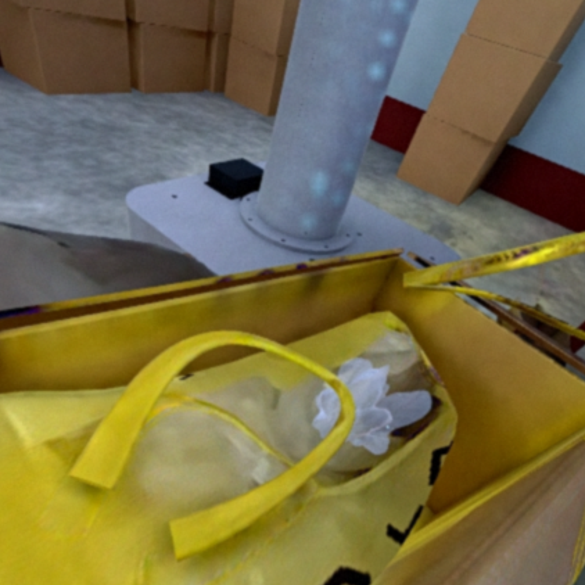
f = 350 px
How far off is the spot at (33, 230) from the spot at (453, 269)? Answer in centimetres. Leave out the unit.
34.6
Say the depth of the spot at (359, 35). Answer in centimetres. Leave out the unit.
54.3
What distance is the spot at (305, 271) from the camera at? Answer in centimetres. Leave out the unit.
23.6
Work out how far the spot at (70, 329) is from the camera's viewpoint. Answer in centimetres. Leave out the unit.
14.0
